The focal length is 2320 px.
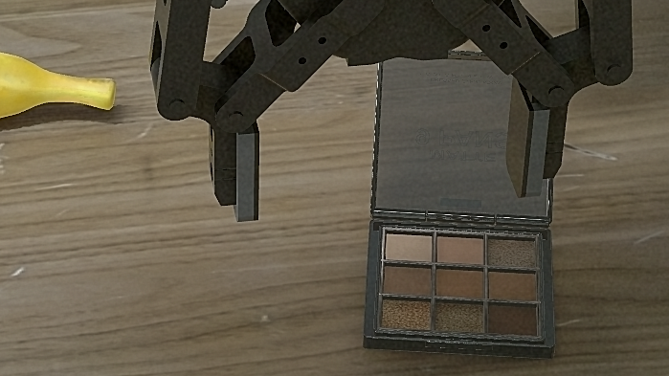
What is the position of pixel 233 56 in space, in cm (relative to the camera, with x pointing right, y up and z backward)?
(-3.1, 4.1, -71.8)

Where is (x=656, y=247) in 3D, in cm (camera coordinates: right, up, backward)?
(12.0, -2.2, -87.2)

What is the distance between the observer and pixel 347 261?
0.861 meters

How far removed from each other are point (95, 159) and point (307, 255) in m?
0.101

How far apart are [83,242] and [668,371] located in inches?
8.69

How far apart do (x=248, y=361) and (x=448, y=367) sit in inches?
2.77

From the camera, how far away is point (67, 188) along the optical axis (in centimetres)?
89.0

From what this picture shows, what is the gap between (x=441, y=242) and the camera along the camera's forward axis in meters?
0.861

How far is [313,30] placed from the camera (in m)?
0.687

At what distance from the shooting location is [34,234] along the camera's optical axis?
868mm

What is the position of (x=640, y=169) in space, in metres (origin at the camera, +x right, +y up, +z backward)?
(0.119, 0.007, -0.909)

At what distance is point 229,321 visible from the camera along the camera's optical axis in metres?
0.833

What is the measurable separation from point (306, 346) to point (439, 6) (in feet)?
0.593

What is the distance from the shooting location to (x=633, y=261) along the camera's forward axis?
34.06 inches

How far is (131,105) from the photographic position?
36.76 inches

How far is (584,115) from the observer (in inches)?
36.86
